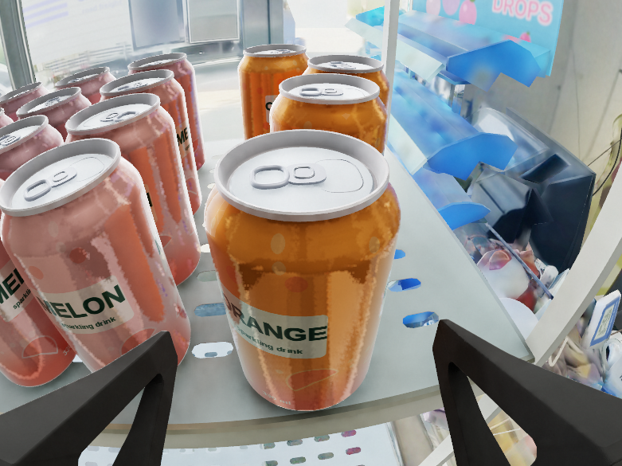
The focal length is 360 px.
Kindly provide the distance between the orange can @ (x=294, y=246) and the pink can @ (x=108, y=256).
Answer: 69 millimetres
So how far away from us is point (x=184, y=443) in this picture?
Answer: 153 millimetres
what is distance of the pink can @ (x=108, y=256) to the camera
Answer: 110 millimetres
